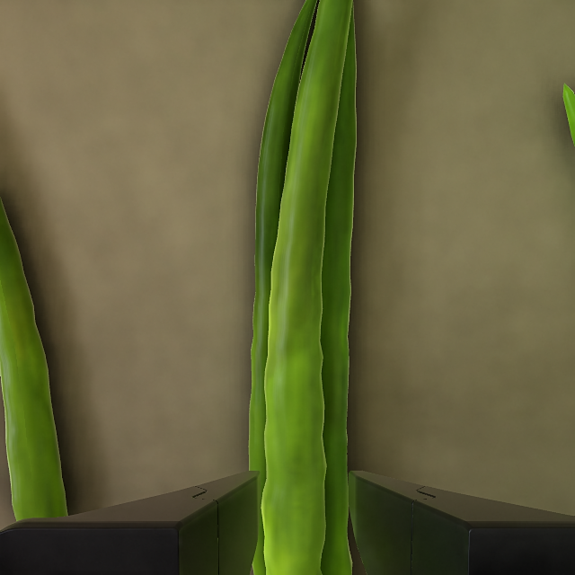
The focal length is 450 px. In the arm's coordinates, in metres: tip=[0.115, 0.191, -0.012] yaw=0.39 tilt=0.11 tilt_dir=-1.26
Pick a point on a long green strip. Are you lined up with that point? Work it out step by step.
Long green strip: at (286, 465)
Going straight down, the gripper lands at: (303, 469)
Offset right in the image ≈ -0.005 m
Offset up in the image ≈ 0.001 m
Image right, in the arm's axes = (cos(yaw), sin(yaw)) = (cos(0.39), sin(0.39)) = (0.925, 0.380)
Image up, in the arm's axes = (-sin(yaw), cos(yaw)) = (-0.380, 0.925)
Move = offset right × image right + offset up × image up = -0.005 × (0.925, 0.380) + 0.001 × (-0.380, 0.925) = (-0.005, -0.001) m
New position = tip + move = (0.115, 0.191) + (-0.005, -0.001) = (0.110, 0.190) m
Length of the move = √((-0.005)² + (-0.001)²) = 0.005 m
Lined up (within 0.02 m)? 0.005 < 0.02, so yes
